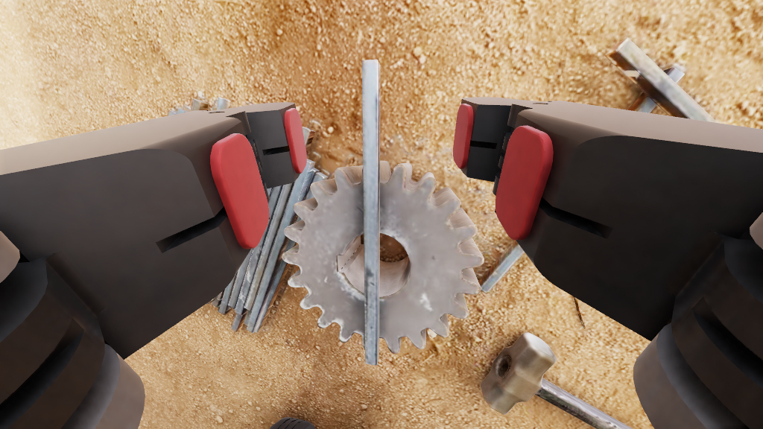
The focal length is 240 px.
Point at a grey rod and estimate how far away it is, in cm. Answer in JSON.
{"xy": [372, 346], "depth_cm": 21.9}
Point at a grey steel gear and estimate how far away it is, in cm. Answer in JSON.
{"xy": [427, 285], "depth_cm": 20.8}
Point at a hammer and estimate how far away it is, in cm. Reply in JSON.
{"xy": [511, 376], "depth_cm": 25.6}
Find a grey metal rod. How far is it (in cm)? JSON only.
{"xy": [670, 94], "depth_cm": 19.2}
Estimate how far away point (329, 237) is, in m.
0.215
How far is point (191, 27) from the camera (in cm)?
28.1
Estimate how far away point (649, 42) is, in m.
0.205
